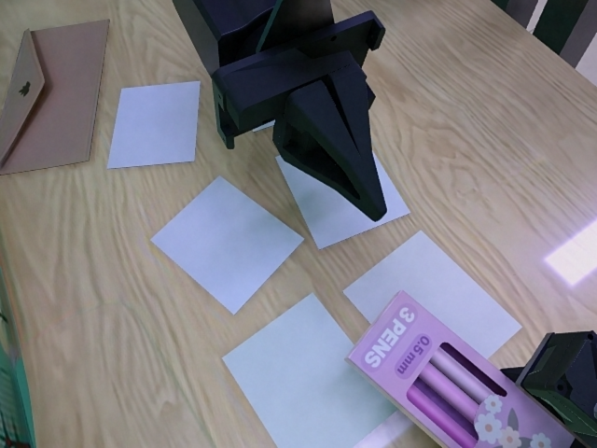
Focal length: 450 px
Along the camera's viewing axis, the spot at (x=350, y=360) is 10.8 in out.
Along the camera's viewing axis, the pale pink pen at (x=442, y=362) is 11.0 in out.
Along the camera's viewing axis, the white card at (x=234, y=223) is 16.2 in out.
Along the camera's viewing axis, the magenta pen at (x=431, y=410) is 10.6 in out.
Along the camera's viewing axis, the spot at (x=337, y=380) is 13.4 in out.
Along the camera's viewing axis, the brown envelope at (x=33, y=125) is 19.2 in out.
Of the spot at (x=374, y=375) and the spot at (x=94, y=437), the more remote from the camera is the spot at (x=94, y=437).
